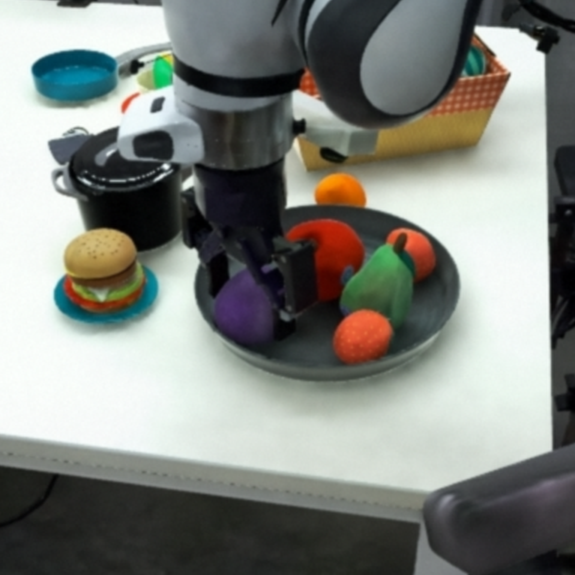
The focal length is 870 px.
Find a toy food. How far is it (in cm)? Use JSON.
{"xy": [99, 252], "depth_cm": 80.5}
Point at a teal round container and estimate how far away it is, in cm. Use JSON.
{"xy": [69, 69], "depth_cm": 122.0}
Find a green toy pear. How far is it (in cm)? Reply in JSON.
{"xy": [379, 292], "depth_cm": 77.1}
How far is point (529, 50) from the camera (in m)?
1.259
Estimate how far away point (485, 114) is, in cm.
102.7
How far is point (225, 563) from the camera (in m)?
1.544
